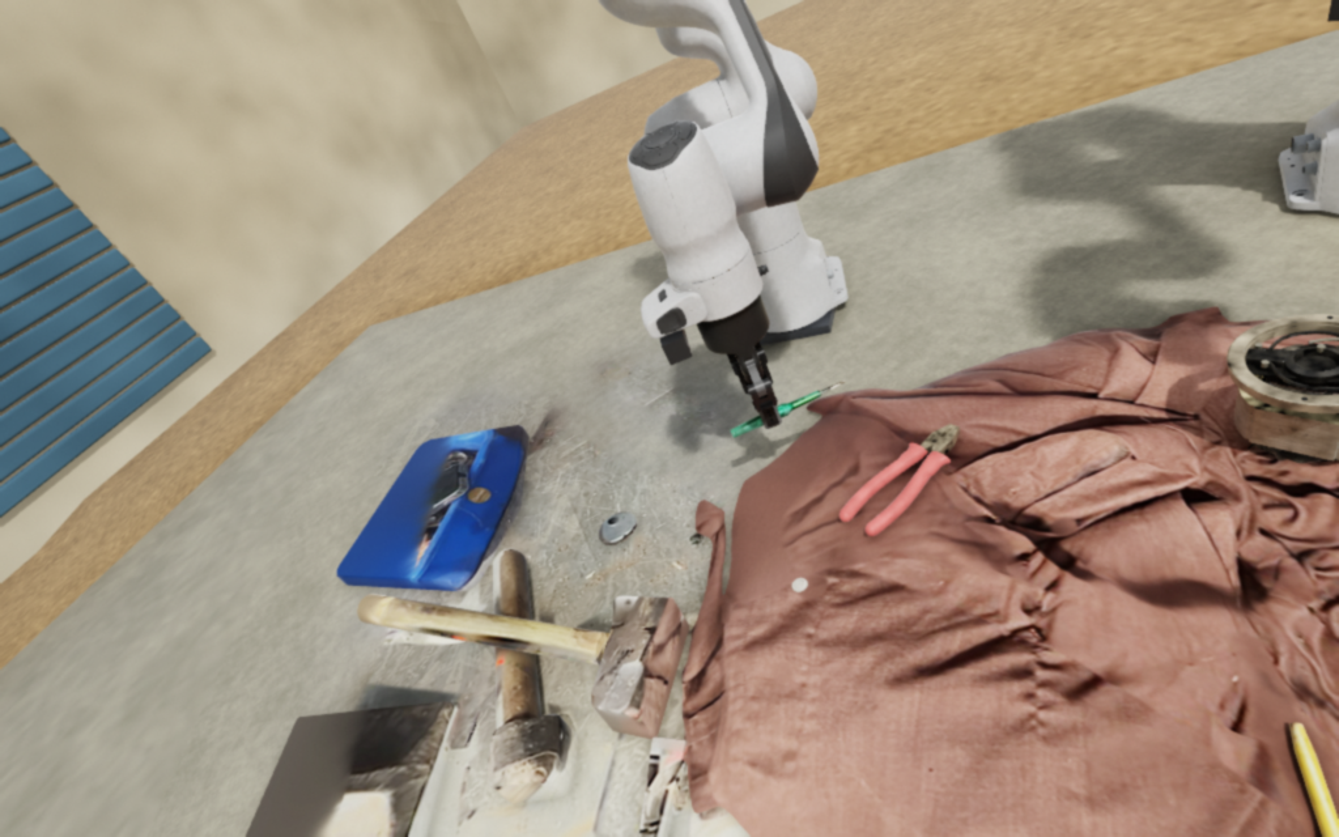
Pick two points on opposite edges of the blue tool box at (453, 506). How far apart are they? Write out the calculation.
Real size ~ 34.9 cm
Endpoints: (399, 588), (507, 426)
Size in pixels = sqrt((507 - 399)**2 + (588 - 426)**2) = 195 px
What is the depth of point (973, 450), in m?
0.713
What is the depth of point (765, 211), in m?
1.008
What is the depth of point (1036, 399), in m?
0.727
